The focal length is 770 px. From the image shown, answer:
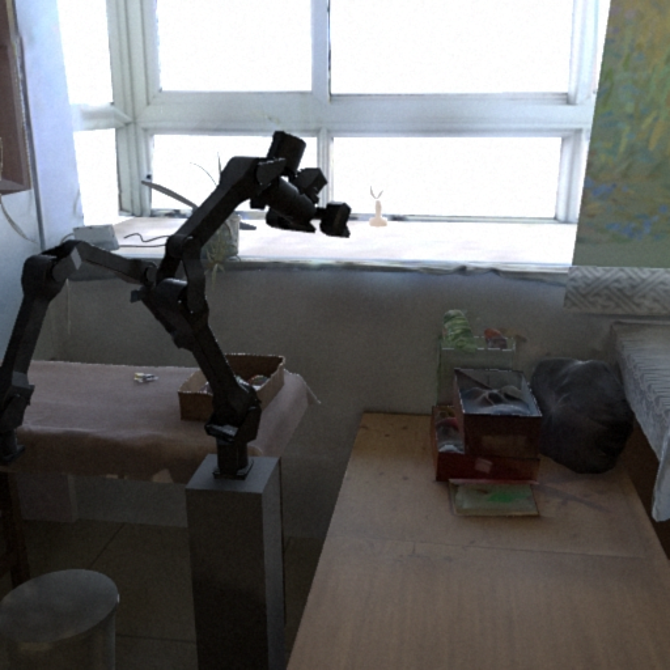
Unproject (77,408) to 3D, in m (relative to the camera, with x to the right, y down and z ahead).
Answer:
(-0.572, 0.164, 1.713)

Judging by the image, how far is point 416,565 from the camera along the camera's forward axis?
1.57 m

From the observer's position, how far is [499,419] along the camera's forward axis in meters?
1.82

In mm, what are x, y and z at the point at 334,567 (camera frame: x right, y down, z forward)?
(-1, 472, 1566)

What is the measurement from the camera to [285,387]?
1.83 meters

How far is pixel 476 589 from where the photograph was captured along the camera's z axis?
4.889 feet

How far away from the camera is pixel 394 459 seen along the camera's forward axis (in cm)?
203.1

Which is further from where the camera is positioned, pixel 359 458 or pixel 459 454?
pixel 359 458

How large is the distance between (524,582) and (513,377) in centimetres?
71.6

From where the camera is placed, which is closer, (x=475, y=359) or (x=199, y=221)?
(x=199, y=221)

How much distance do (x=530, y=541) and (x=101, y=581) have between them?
1014 mm

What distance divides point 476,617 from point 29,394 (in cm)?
94.1

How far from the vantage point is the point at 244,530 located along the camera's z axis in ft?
4.53

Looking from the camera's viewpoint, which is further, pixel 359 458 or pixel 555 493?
pixel 359 458

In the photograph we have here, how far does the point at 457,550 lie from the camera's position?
1.62 m

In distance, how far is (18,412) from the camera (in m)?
1.46

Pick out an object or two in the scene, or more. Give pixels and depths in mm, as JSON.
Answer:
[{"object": "dark red storage box", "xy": [507, 452], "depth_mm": 1853}]

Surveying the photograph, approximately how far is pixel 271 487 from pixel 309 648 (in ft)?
0.94
